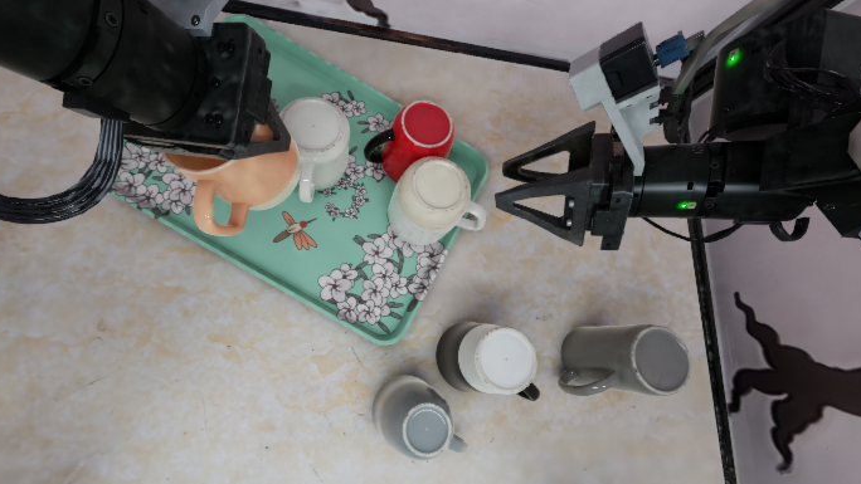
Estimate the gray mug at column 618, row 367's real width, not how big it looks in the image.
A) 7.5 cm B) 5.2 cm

A

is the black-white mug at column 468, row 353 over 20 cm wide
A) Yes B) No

B

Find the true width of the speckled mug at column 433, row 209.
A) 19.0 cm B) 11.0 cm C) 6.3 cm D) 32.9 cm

B

